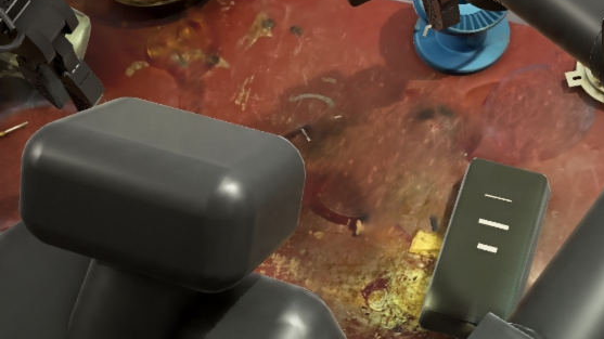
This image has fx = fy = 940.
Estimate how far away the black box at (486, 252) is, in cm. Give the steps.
Real size: about 10.8 cm
Edges: (443, 239), (531, 266)
Size in the image = sqrt((531 - 443)^2 + (266 - 239)^2) = 92 px
Depth = focal length * real size / size in the image = 940 * 10.8 / 92 = 110.3 cm
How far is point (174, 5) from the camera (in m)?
1.372
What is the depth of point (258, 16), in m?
1.357
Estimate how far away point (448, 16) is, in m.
1.129
